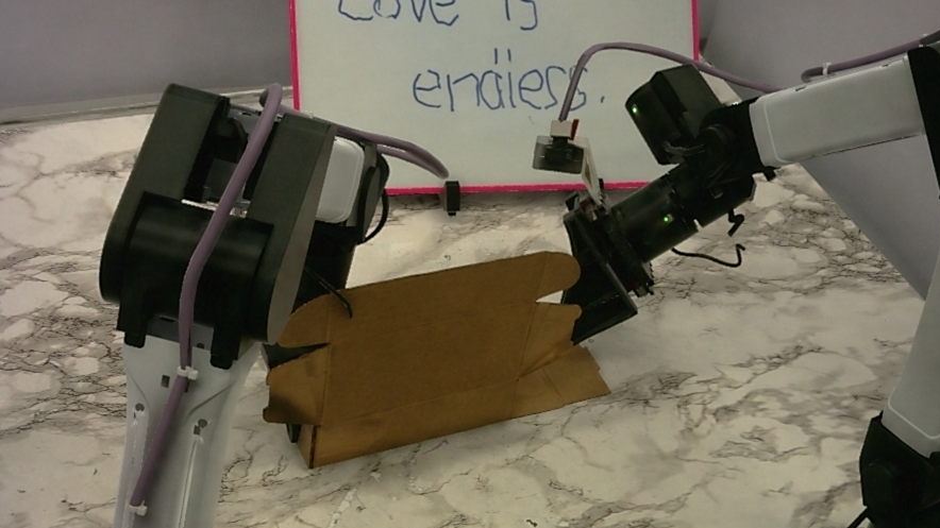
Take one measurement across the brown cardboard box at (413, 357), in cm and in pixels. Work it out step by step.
Real size ≈ 26.2 cm
Edges: (269, 393), (579, 317)
Size in pixels = √((579 − 269)² + (393 − 317)²) = 319 px
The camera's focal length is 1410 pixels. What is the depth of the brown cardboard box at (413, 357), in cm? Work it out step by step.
Depth = focal length × real size ÷ size in pixels = 1410 × 26.2 ÷ 319 = 115.8 cm
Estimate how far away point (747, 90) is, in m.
1.734
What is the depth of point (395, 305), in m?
1.052
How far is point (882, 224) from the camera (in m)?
1.558
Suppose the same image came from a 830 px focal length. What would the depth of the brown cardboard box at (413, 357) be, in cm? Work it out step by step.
Depth = focal length × real size ÷ size in pixels = 830 × 26.2 ÷ 319 = 68.2 cm
